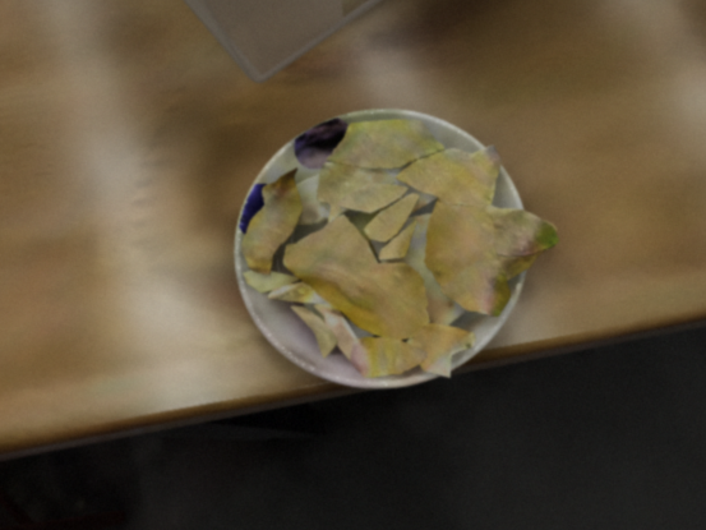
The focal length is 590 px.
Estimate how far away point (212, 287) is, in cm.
30.0
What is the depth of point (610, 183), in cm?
30.3
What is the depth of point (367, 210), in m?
0.274
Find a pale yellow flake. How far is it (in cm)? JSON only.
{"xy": [381, 139], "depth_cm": 28.4}
